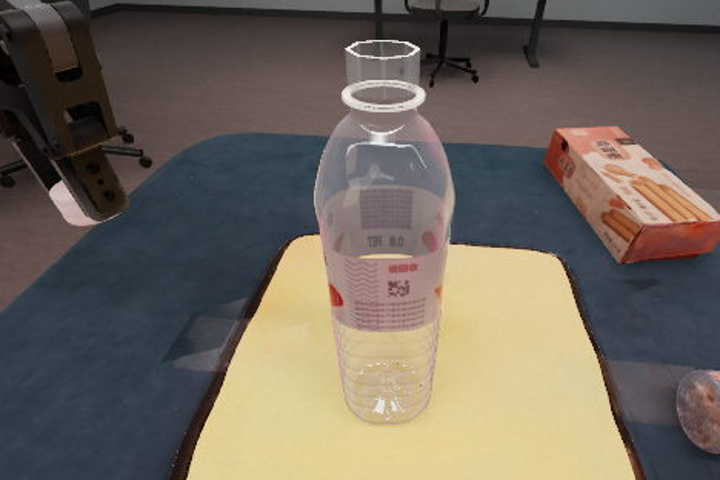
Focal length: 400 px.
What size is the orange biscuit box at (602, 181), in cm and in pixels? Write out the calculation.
Actual span ~ 23.0 cm
Edge pixels: (551, 138), (693, 258)
Span in the image = sqrt((693 - 551)**2 + (258 - 138)**2) = 186 px
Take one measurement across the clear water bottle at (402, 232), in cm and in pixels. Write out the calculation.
Actual span ~ 5.7 cm
Edge pixels: (320, 232), (450, 232)
Span in the image = 450 - 320 = 130 px
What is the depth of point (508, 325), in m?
0.343
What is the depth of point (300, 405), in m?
0.286
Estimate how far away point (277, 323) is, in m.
0.341
